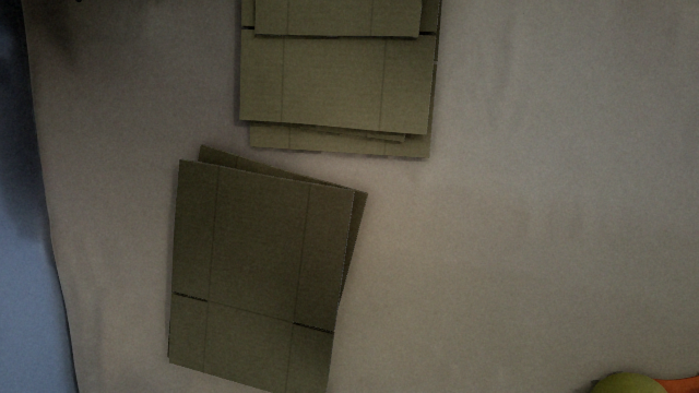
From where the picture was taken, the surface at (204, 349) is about 59.2cm away.
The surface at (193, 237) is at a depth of 56.5cm.
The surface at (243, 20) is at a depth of 51.6cm.
